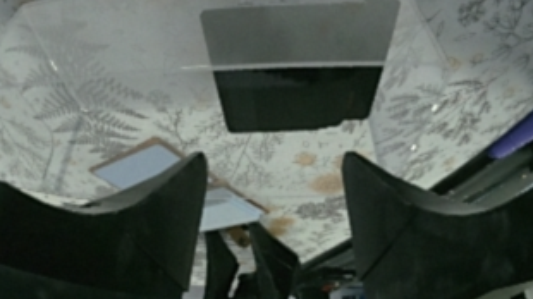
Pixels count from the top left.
Fingertips: closer than 300 mm to the clear plastic box at (100, 105)?
(A) No
(B) Yes
B

